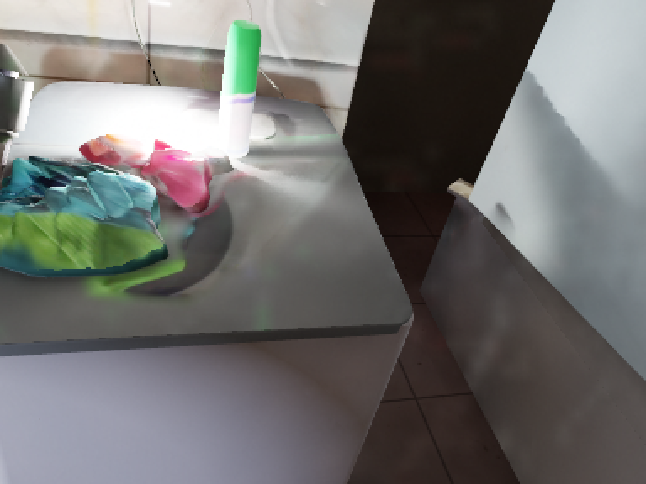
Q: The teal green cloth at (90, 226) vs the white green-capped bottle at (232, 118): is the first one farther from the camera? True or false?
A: false
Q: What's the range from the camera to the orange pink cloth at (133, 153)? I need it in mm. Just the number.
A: 949
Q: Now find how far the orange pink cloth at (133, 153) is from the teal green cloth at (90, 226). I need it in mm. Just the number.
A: 198
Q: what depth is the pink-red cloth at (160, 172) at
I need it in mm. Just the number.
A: 919
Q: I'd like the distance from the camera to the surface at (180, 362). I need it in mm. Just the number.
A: 785
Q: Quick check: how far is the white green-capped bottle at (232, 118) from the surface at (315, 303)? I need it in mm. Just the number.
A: 372
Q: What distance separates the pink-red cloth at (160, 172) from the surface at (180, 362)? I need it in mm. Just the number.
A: 313
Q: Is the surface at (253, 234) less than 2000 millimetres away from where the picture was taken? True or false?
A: true
